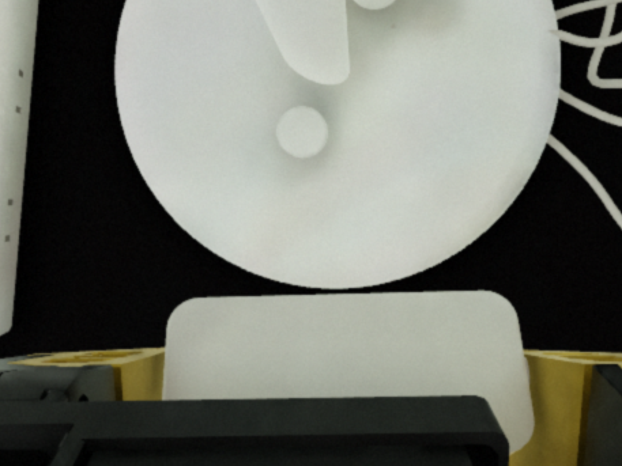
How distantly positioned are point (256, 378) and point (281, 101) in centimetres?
13.6

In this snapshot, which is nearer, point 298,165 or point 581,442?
point 581,442

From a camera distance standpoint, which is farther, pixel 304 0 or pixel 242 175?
pixel 242 175

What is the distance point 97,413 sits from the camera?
0.278 ft

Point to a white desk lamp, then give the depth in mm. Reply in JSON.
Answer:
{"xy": [338, 103], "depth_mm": 247}

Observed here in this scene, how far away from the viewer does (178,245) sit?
269mm

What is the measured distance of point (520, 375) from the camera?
0.133 meters

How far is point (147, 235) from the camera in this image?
27.0 cm

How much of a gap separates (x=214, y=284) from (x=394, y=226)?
7.0 centimetres

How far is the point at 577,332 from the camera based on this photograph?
260 mm

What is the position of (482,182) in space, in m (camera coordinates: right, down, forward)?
(0.057, -0.017, 0.245)

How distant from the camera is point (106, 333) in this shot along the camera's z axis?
0.272m

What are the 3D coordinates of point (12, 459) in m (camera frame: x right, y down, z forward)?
(-0.034, 0.026, 0.087)

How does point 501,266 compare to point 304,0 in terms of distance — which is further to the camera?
point 501,266

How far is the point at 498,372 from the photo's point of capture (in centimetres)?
13.3

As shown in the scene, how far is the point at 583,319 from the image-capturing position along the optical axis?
26.0 cm

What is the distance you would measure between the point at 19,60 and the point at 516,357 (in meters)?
0.199

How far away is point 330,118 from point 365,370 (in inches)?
5.15
